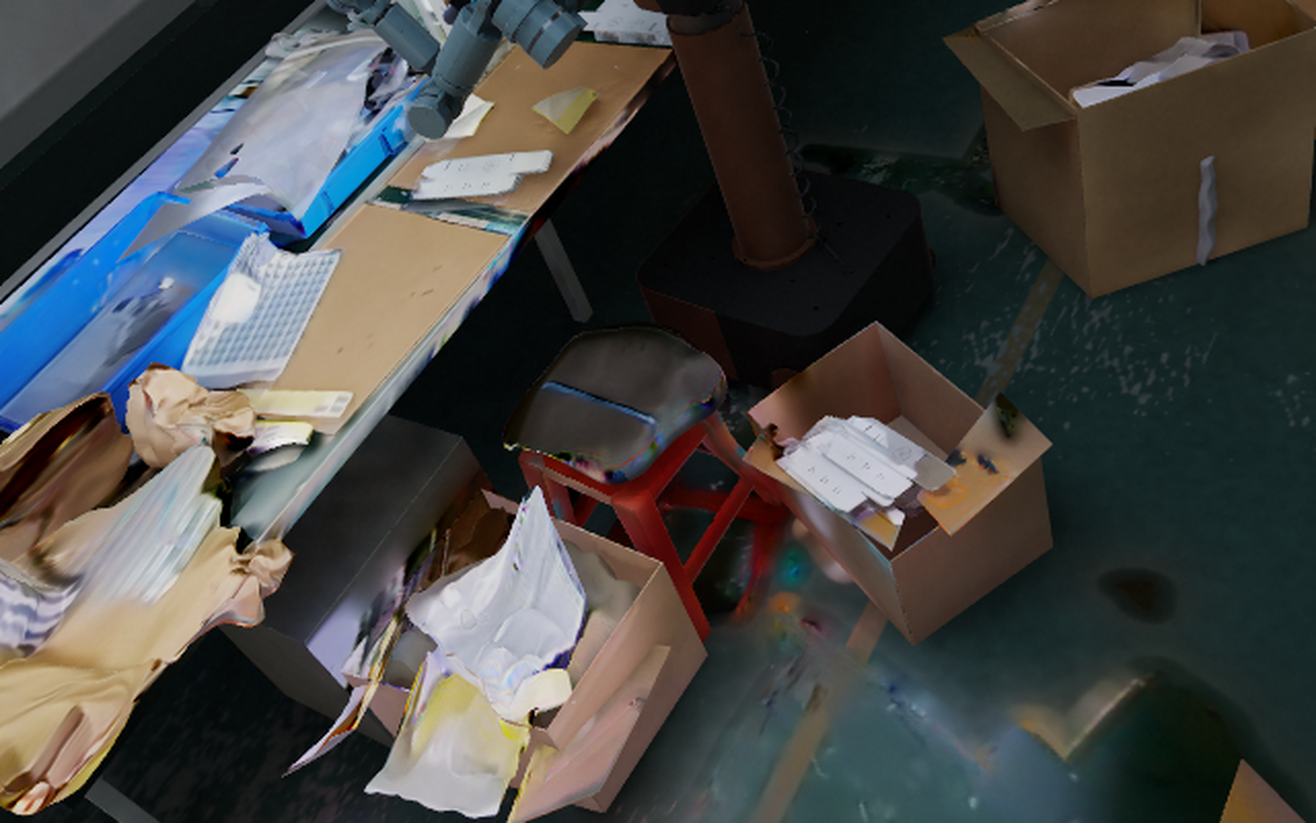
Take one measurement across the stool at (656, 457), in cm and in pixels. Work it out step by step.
True span: about 47.0 cm
Endpoints: (549, 368), (731, 521)
Apparent span = sqrt((731 - 549)^2 + (521 - 368)^2) = 238 px
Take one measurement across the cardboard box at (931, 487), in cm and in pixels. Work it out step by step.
True span: about 55.8 cm
Endpoints: (816, 360), (1010, 575)
Apparent span = sqrt((1010 - 816)^2 + (575 - 360)^2) = 290 px
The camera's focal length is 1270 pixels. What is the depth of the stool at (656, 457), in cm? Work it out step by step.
Depth = focal length * true span / apparent span = 1270 * 47.0 / 238 = 250.8 cm
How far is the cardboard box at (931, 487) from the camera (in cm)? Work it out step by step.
Depth = focal length * true span / apparent span = 1270 * 55.8 / 290 = 244.4 cm
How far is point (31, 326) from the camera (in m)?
2.510
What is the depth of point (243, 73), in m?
3.134
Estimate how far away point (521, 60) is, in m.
2.761
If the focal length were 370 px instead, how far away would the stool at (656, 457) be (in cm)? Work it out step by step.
Depth = focal length * true span / apparent span = 370 * 47.0 / 238 = 73.1 cm
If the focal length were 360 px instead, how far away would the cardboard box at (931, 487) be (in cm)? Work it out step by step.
Depth = focal length * true span / apparent span = 360 * 55.8 / 290 = 69.3 cm
